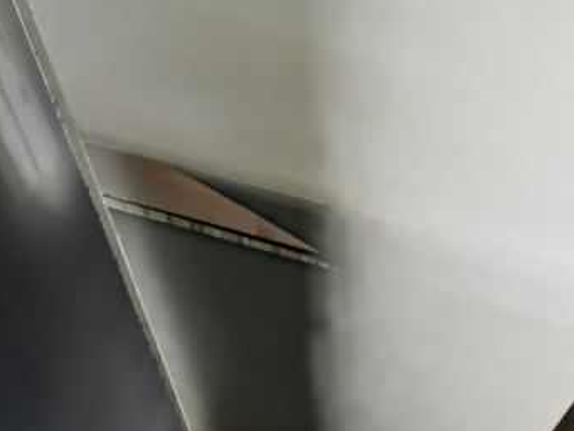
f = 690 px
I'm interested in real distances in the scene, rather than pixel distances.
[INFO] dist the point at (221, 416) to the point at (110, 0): 101 cm
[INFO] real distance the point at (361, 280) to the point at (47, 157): 41 cm
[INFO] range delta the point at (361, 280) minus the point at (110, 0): 22 cm
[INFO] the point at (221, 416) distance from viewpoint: 142 cm
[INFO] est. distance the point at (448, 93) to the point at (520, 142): 7 cm
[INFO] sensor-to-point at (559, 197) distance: 62 cm
